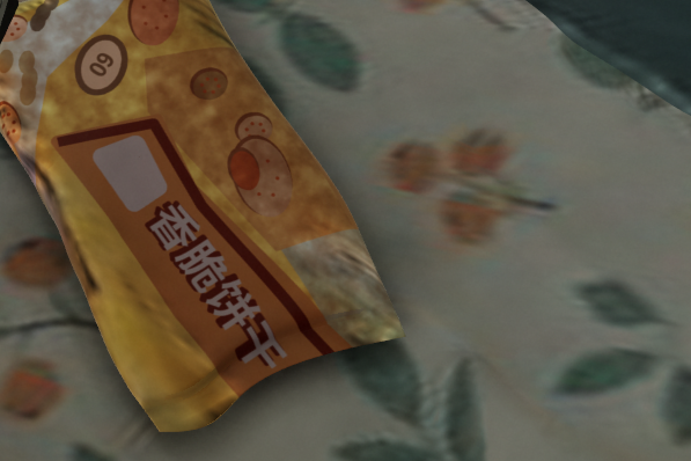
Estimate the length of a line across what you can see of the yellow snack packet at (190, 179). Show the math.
Real span ≈ 8.6 cm
Endpoints: (64, 244), (293, 128)
Apparent span = √((293 - 64)² + (244 - 128)²) = 257 px
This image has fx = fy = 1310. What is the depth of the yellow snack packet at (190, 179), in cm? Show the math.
Distance = focal length · real span / apparent span = 1310 · 8.6 / 257 = 43.8 cm
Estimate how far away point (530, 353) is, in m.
0.428
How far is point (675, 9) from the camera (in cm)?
47.7
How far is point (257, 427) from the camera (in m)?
0.416
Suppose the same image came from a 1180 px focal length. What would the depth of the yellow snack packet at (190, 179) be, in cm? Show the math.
Distance = focal length · real span / apparent span = 1180 · 8.6 / 257 = 39.5 cm
